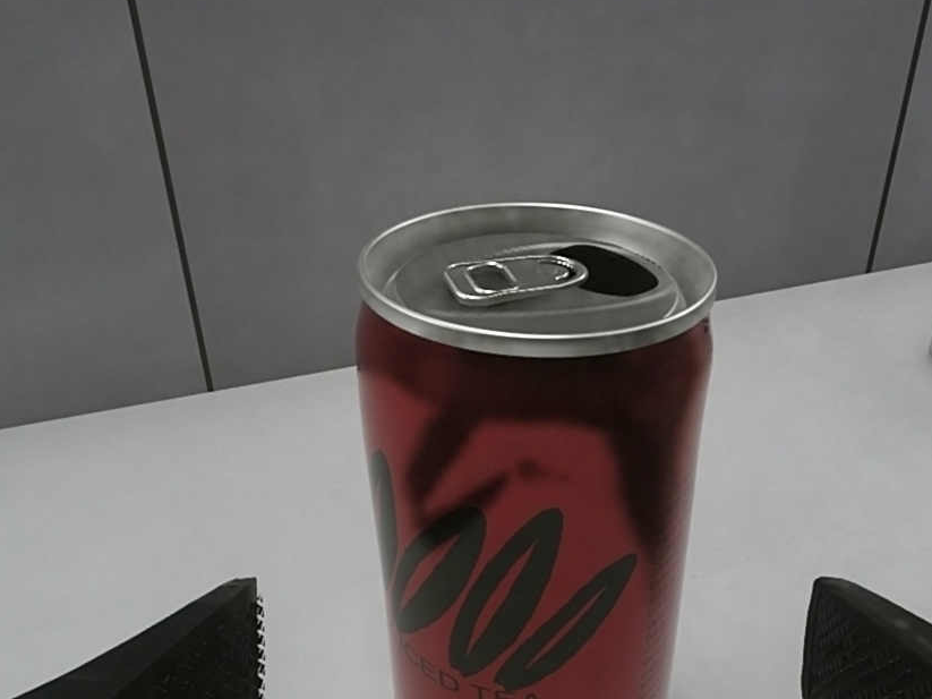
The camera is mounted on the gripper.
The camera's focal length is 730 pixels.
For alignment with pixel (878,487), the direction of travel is right.
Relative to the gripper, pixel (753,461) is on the right.
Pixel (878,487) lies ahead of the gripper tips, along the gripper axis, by 0.17 m.
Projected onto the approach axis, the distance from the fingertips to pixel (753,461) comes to 0.18 m.
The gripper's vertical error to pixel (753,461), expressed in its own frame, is 0.04 m down.
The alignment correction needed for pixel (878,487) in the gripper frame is 0.14 m to the right and 0.04 m down.
